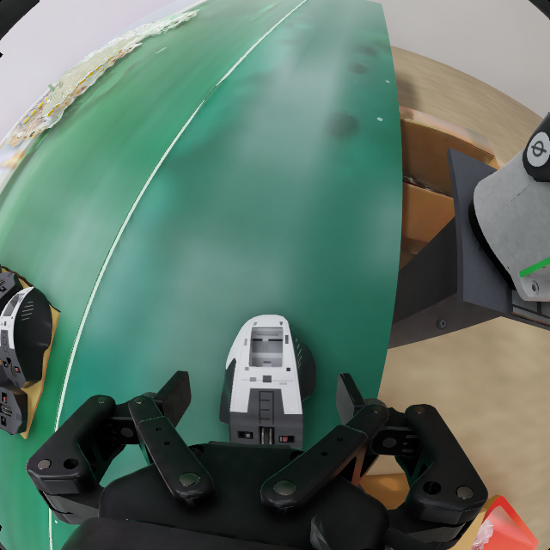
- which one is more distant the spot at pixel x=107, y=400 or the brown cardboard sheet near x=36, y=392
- the brown cardboard sheet near x=36, y=392
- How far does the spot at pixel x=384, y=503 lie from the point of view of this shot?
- roughly 52.5 cm
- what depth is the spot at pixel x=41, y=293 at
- roughly 22.6 cm
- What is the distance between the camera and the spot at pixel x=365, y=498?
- roughly 5.2 cm
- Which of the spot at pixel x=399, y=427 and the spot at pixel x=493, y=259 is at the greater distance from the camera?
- the spot at pixel x=493, y=259
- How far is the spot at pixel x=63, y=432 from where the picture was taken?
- roughly 6.4 cm
